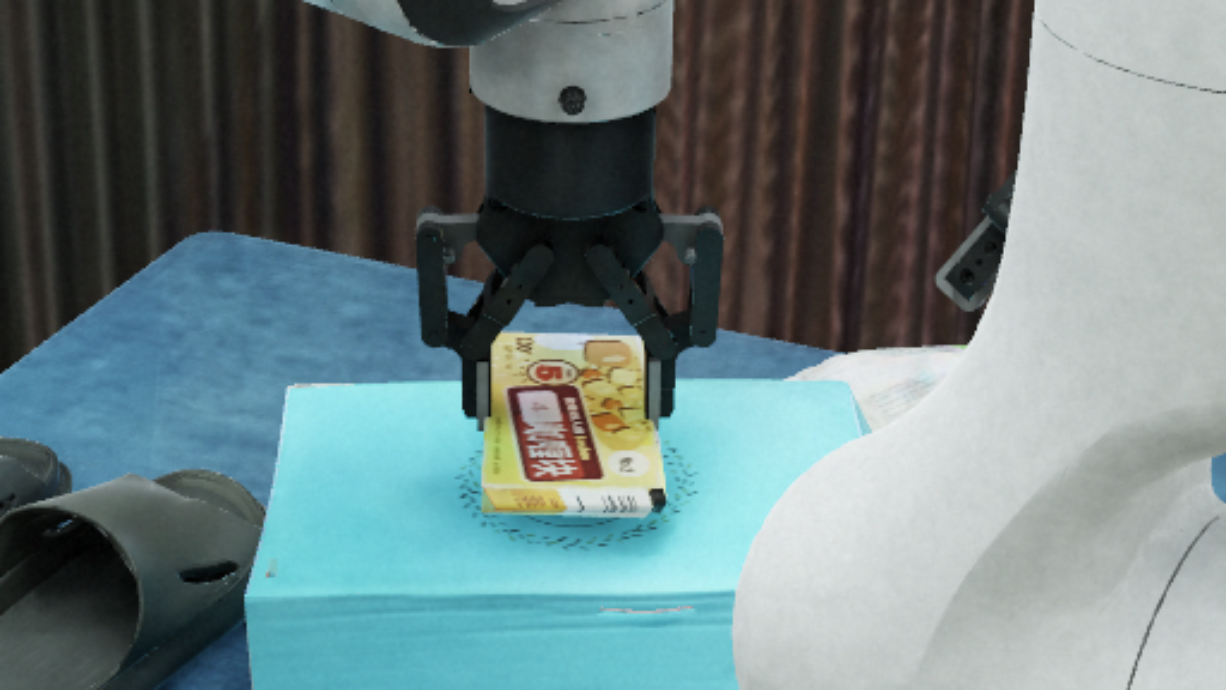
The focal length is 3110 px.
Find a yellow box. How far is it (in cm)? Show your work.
Position in the image: (539, 449)
Edge pixels: (483, 425), (653, 425)
Apparent span = 653 - 483 = 170 px
Physical span ≈ 7.7 cm
Depth = focal length · physical span / apparent span = 3110 · 7.7 / 170 = 140.9 cm
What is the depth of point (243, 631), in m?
1.519
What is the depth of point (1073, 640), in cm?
78.4
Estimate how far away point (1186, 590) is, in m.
0.786
